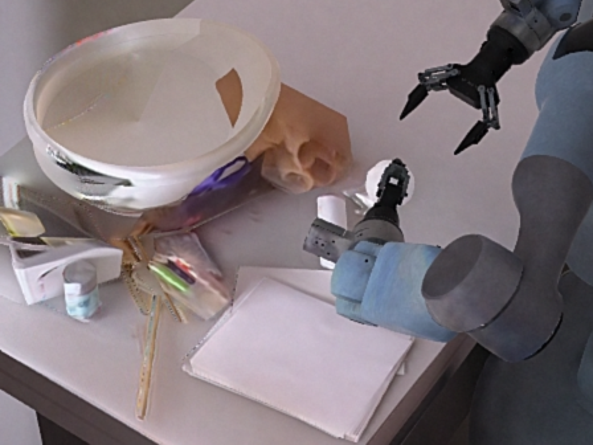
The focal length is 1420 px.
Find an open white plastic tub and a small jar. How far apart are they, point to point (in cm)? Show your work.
Open white plastic tub: pixel (122, 109), depth ~ 224.6 cm
Small jar: pixel (77, 272), depth ~ 195.4 cm
Offset across the image ~ 22.4 cm
Depth offset = 224.6 - 195.4 = 29.2 cm
Distance = sqrt(offset across the image**2 + depth offset**2) = sqrt(22.4**2 + 29.2**2) = 36.8 cm
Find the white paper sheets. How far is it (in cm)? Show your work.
Location: (298, 375)
Edge pixels: (227, 321), (384, 390)
Apparent size = sqrt((384 - 227)**2 + (390 - 321)**2) = 171 px
Actual size ~ 24.4 cm
Distance from the camera = focal length * actual size / apparent size = 1420 * 24.4 / 171 = 202.6 cm
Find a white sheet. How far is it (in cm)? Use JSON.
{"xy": [302, 278], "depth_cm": 204.2}
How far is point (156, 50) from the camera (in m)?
2.363
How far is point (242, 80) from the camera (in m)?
2.224
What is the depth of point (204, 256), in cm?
206.8
